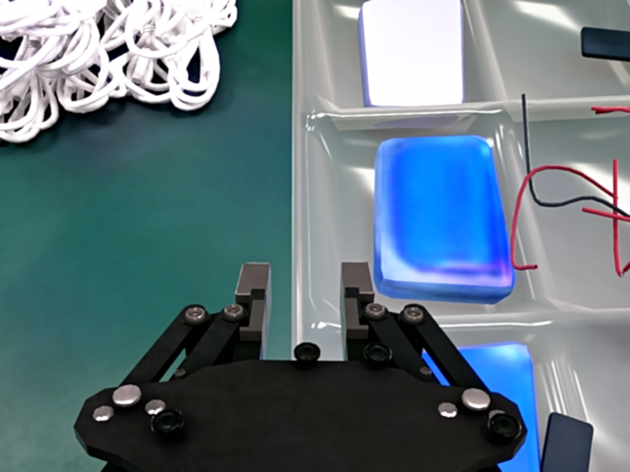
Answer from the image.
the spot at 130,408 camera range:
5.0 in
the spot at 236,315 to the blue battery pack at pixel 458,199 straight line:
5.1 in
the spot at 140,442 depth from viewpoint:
4.7 in
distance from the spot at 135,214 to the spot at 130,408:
6.5 in
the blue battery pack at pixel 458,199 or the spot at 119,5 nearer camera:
The blue battery pack at pixel 458,199
